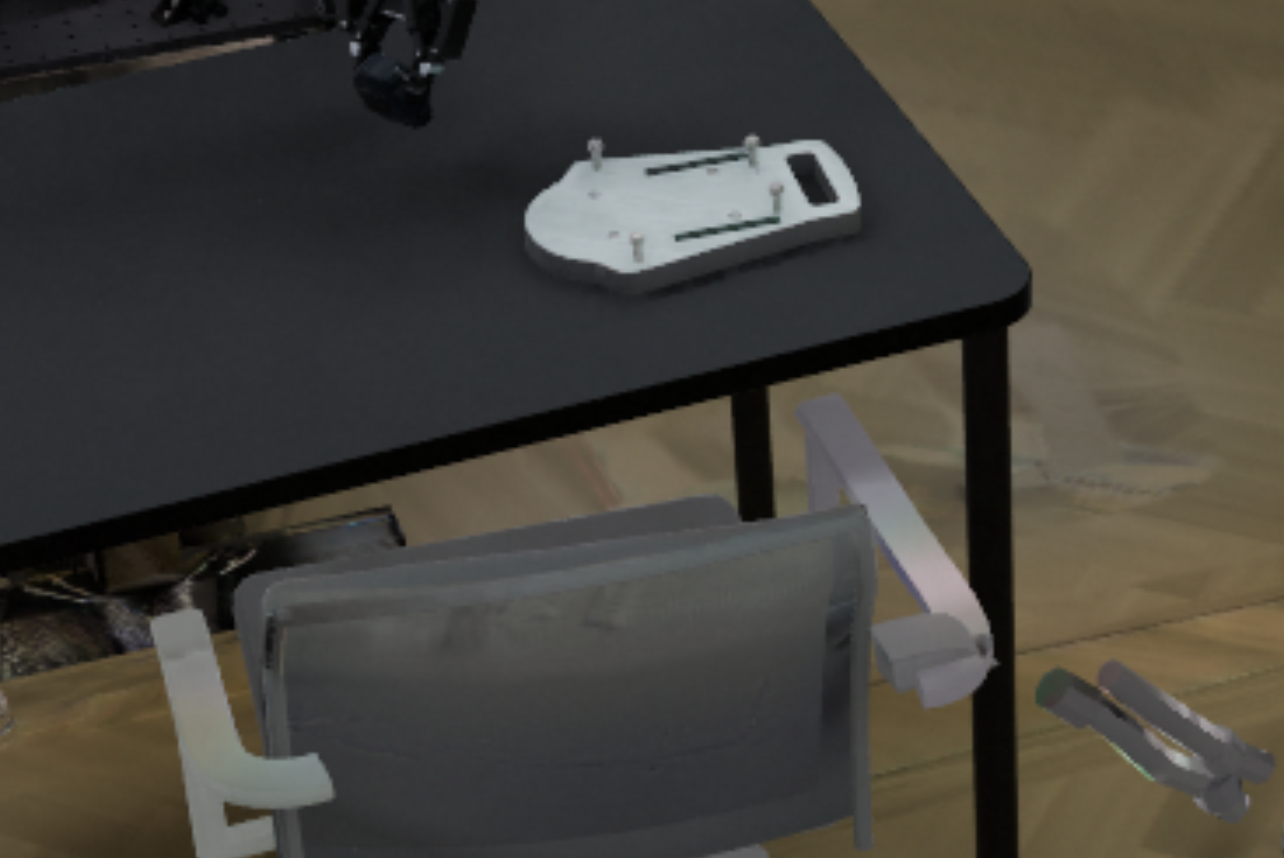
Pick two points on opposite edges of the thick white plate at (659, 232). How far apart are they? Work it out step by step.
Physical size ≈ 28.2 cm
Edge pixels: (525, 219), (859, 211)
Apparent size = √((859 − 525)² + (219 − 211)²) = 334 px
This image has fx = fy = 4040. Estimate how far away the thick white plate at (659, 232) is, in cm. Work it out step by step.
Depth = focal length × physical size ÷ apparent size = 4040 × 28.2 ÷ 334 = 341.1 cm
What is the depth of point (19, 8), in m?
3.837
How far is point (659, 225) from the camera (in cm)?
338.6
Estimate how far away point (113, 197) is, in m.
3.539
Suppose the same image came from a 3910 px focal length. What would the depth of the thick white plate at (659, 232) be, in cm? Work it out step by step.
Depth = focal length × physical size ÷ apparent size = 3910 × 28.2 ÷ 334 = 330.1 cm
